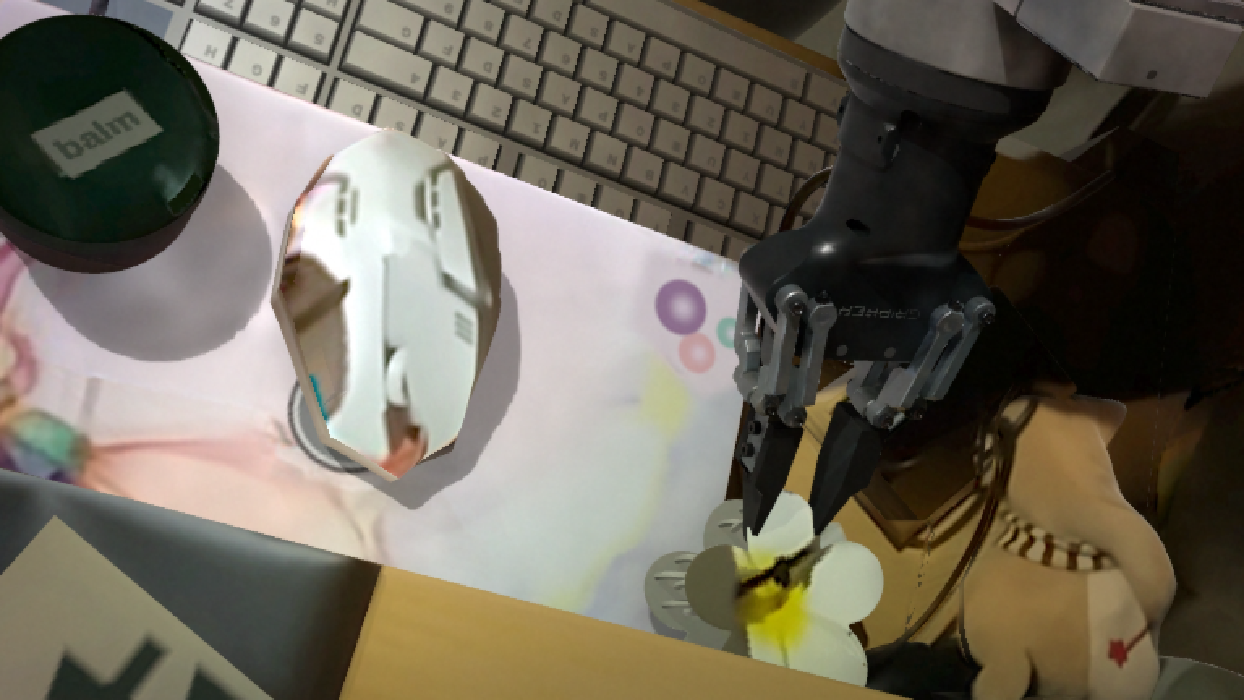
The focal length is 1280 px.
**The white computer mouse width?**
Close to 8.4 cm.

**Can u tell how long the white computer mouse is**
12.1 cm.

